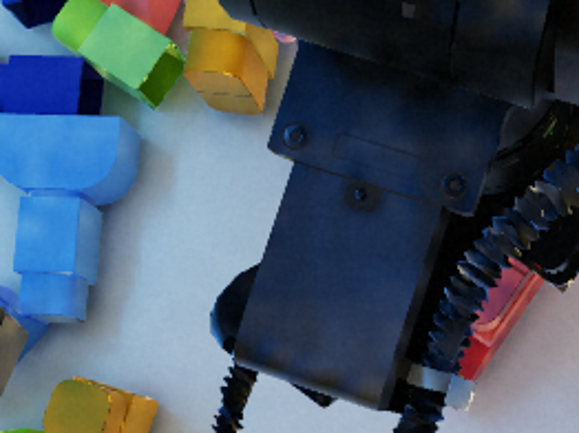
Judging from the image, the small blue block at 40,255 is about 6.1 centimeters long.
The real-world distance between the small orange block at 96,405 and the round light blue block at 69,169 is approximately 12.5 centimeters.
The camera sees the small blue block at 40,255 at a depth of 55.9 centimeters.
